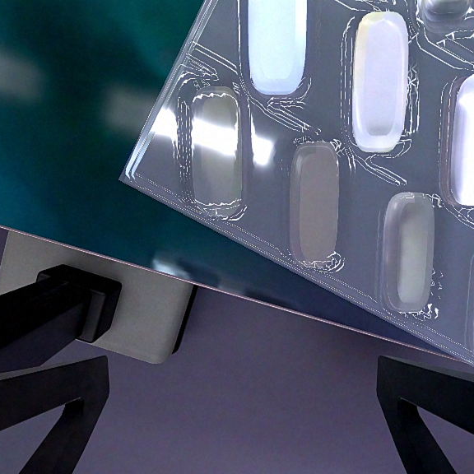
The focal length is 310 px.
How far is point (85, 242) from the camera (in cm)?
19.2
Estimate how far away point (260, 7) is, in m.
0.16
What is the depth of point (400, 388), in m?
0.09
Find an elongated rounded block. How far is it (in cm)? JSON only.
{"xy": [381, 119], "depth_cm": 16.2}
